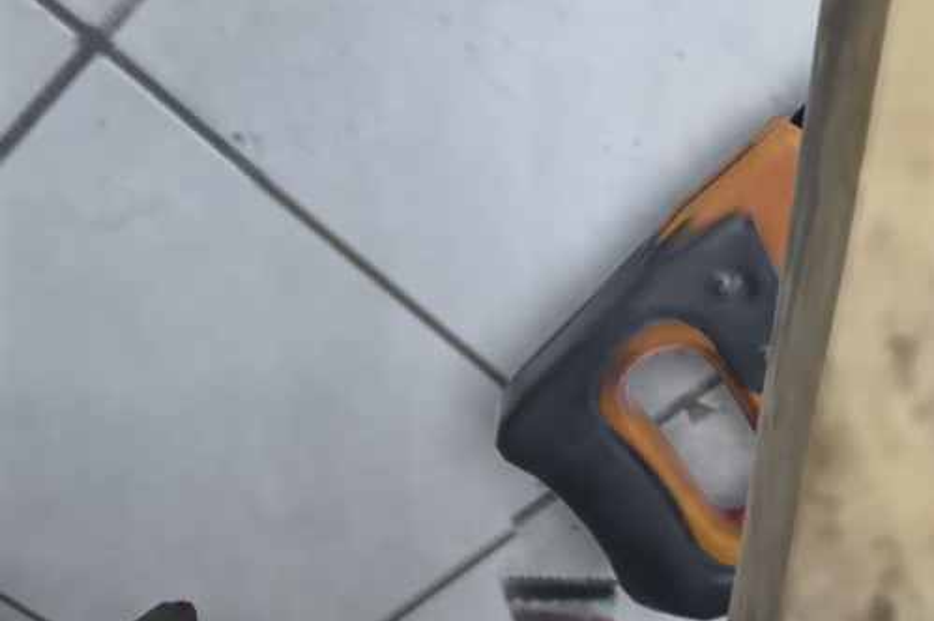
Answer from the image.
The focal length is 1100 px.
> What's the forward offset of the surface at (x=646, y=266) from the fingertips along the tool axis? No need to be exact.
20 cm.
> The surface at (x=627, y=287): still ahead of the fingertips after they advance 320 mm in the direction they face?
No.
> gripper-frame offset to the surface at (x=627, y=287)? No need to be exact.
1 cm right, then 3 cm down, then 20 cm forward.
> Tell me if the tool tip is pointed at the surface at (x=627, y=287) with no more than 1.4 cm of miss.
No.
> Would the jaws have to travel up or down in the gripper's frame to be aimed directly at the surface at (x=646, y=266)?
Down.
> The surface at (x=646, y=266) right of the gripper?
Yes.
